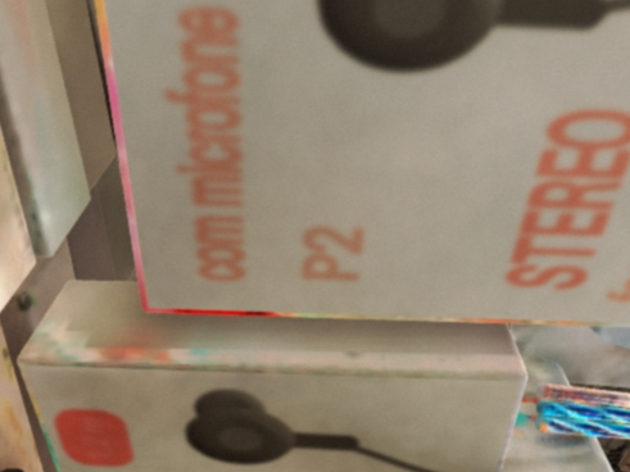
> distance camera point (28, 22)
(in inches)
3.7 inches
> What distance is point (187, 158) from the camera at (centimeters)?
6.4 centimeters
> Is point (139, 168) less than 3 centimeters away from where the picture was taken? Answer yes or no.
No
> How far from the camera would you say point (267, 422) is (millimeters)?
89 millimeters
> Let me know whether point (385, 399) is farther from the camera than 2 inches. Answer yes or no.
Yes
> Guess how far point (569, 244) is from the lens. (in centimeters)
7.1 centimeters
